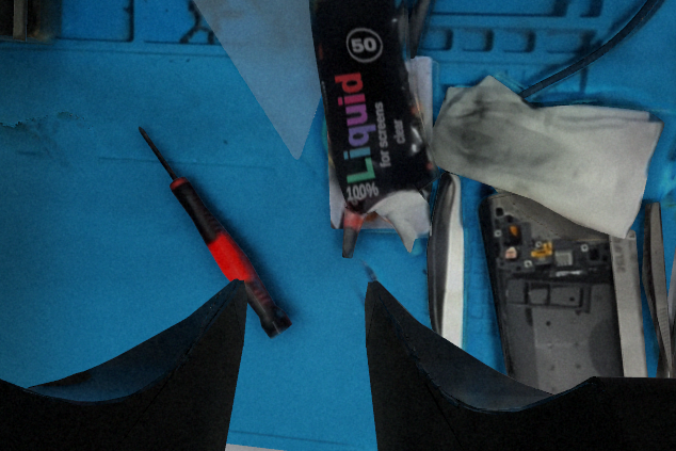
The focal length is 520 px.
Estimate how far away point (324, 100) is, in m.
0.274
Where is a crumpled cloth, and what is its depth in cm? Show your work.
Pixel: (557, 157)
Edges: (438, 114), (647, 179)
Size in pixels = √((647 - 438)² + (179 - 114)²) = 219 px
True size ≈ 10.8 cm
Depth = focal length × true size / size in pixels = 520 × 10.8 / 219 = 25.6 cm
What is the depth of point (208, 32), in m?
0.287
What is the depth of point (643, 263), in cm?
27.0
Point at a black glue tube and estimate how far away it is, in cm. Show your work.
Pixel: (392, 137)
Edges: (322, 98), (412, 83)
Size in pixels = √((412 - 322)² + (98 - 83)²) = 91 px
True size ≈ 4.7 cm
Depth = focal length × true size / size in pixels = 520 × 4.7 / 91 = 26.9 cm
